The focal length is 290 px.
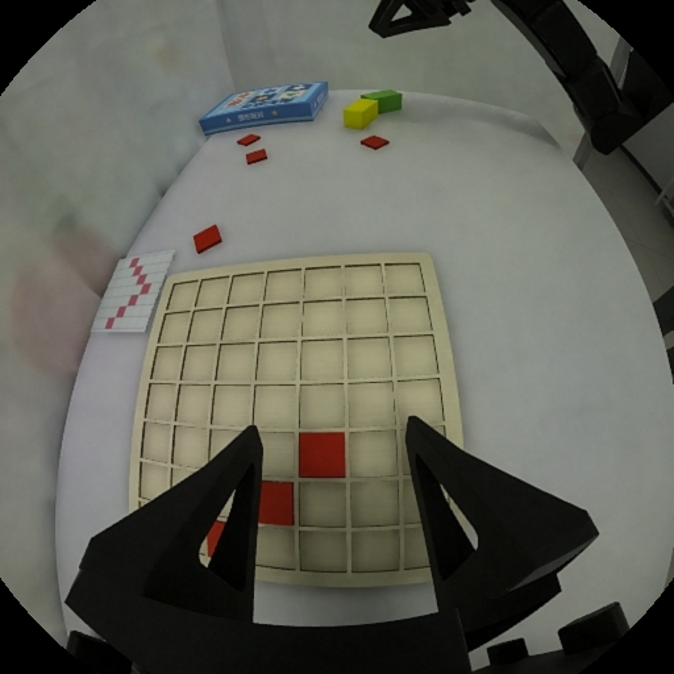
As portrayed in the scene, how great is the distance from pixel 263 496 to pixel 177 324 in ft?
0.473

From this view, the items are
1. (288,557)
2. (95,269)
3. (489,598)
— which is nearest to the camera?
(489,598)

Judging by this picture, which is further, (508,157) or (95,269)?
(508,157)

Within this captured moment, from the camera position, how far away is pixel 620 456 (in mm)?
129

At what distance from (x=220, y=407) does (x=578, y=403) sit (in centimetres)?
25.4

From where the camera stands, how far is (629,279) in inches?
7.51

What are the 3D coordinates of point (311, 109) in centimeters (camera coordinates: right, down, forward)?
(-3.7, -33.0, 32.2)

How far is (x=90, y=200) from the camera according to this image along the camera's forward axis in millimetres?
195

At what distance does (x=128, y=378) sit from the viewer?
0.625 ft

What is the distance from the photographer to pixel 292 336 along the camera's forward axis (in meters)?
0.188

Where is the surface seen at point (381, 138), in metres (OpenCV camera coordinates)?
(0.055, -0.246, 0.293)

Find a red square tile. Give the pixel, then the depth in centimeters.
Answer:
(320, 460), 15.0 centimeters

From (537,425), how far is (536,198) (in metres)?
0.253

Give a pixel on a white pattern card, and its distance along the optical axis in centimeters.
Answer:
[127, 287], 23.0 centimeters

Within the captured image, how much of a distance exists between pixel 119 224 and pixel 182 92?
0.891 ft

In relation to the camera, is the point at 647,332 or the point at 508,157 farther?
the point at 508,157

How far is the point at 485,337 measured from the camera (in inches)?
7.14

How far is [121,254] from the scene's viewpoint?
10.09 inches

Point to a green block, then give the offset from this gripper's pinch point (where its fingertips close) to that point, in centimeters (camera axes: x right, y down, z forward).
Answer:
(387,98), offset (7.7, -39.5, 21.0)

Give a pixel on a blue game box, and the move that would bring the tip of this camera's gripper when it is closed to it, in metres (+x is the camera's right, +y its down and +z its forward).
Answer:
(295, 99), offset (-0.061, -0.396, 0.216)

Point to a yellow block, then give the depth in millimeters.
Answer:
(362, 117), 297 millimeters

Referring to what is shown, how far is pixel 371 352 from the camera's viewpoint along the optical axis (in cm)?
17.9
